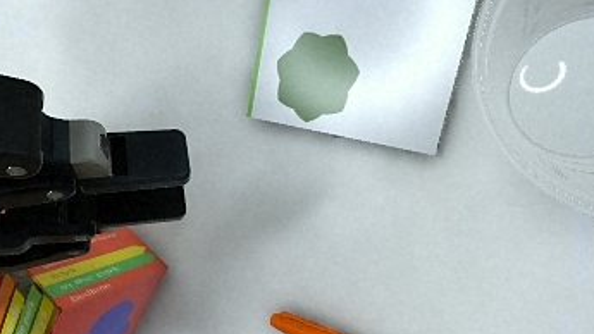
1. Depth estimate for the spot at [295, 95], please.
~245mm
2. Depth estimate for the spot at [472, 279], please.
~221mm
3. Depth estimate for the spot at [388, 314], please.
~240mm
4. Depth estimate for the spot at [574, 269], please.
~202mm
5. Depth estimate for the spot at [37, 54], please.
~358mm
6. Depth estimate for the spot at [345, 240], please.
~249mm
